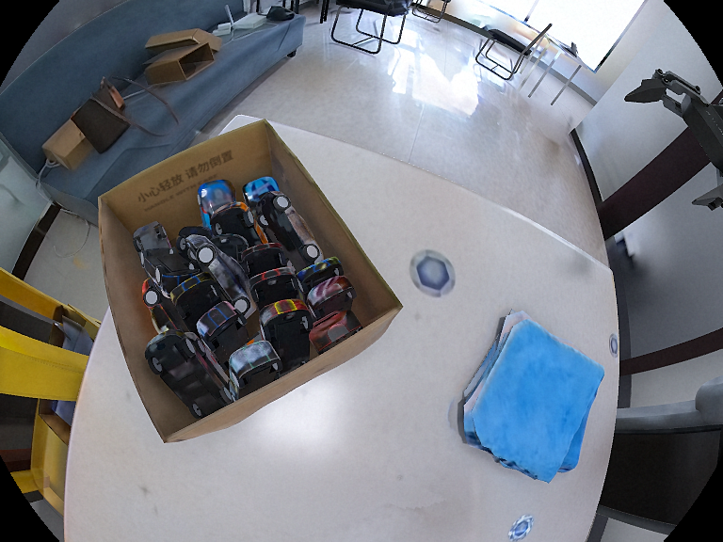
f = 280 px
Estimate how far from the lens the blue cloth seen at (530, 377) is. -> 0.206 m
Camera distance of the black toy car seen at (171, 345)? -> 0.126 m
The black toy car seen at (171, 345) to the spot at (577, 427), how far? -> 0.327 m
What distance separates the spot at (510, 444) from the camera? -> 0.178 m
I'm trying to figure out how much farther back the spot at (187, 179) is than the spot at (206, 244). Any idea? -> 0.027 m
